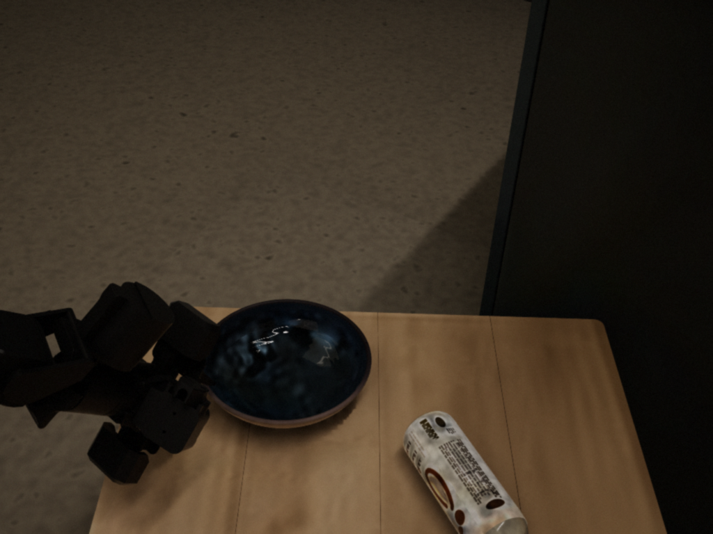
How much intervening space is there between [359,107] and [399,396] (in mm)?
1579

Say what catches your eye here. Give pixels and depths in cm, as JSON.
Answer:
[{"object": "white bottle", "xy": [452, 475], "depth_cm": 90.4}, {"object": "dark blue ceramic bowl", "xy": [278, 348], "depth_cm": 110.3}]

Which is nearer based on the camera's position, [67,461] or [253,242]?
[67,461]

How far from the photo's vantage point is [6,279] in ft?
6.198

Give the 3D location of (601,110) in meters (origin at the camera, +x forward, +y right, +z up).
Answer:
(1.086, 0.304, 0.194)

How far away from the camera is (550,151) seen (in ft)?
3.796

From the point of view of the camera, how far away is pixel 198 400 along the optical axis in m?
0.829

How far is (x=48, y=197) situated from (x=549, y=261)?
1.352 meters

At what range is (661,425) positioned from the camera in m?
1.306

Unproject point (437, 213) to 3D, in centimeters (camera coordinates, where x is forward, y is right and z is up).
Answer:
(212.8, 19.7, 12.9)

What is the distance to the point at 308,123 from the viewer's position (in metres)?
2.437

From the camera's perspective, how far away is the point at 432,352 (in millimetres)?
1124

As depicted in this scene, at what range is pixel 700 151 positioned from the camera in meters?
1.046

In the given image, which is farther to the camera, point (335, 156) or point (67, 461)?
point (335, 156)

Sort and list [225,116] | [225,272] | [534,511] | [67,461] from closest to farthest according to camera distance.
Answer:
[534,511] → [67,461] → [225,272] → [225,116]

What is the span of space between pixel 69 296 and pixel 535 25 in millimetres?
1189

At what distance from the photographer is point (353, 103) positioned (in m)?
2.534

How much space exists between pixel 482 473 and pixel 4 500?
0.923m
